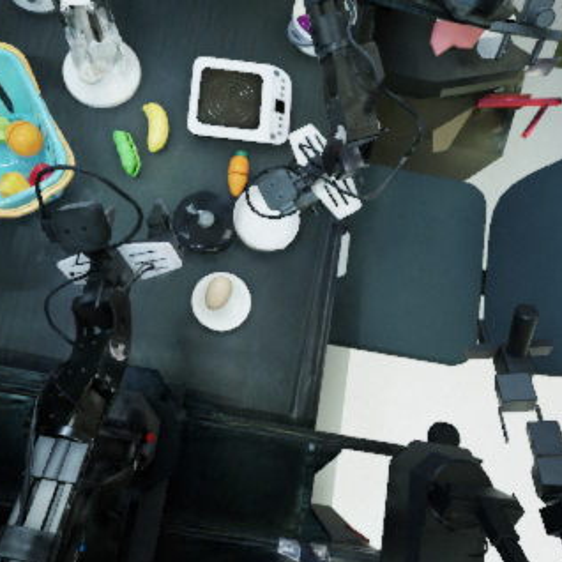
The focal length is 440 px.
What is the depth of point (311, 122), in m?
0.843
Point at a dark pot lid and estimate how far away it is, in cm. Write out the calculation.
Pixel: (202, 212)
Opposite edges: (205, 190), (205, 256)
Apparent span = 256 - 190 = 66 px
Real span: about 11.8 cm
Distance from the camera = focal length * real span / apparent span = 440 * 11.8 / 66 = 78.7 cm
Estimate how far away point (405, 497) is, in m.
0.714
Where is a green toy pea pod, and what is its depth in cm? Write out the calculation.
Pixel: (126, 161)
Opposite edges: (118, 131), (132, 174)
Apparent span = sqrt((132 - 118)^2 + (174 - 131)^2) = 45 px
Real span: about 8.0 cm
Distance from the camera = focal length * real span / apparent span = 440 * 8.0 / 45 = 78.2 cm
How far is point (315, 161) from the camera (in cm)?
61.9
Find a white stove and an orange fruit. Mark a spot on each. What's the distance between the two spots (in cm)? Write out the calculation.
White stove: pixel (244, 115), depth: about 79.7 cm
Orange fruit: pixel (25, 144), depth: about 74.0 cm
Gap across the image: about 37.3 cm
Depth gap = 79.7 - 74.0 = 5.7 cm
Distance = sqrt(gap across the image^2 + depth gap^2) = sqrt(37.3^2 + 5.7^2) = 37.7 cm
